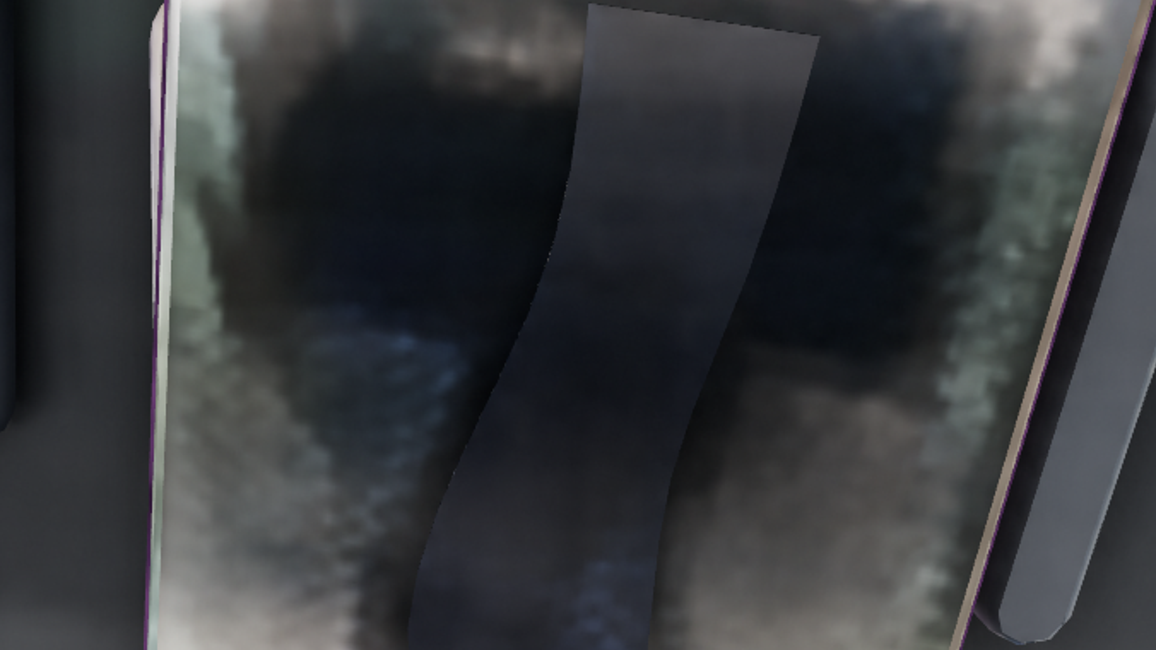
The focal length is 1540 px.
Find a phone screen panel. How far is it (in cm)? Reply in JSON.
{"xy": [695, 60], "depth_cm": 11.9}
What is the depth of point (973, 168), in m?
0.12
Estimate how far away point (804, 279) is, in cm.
12.7
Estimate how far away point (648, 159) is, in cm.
12.2
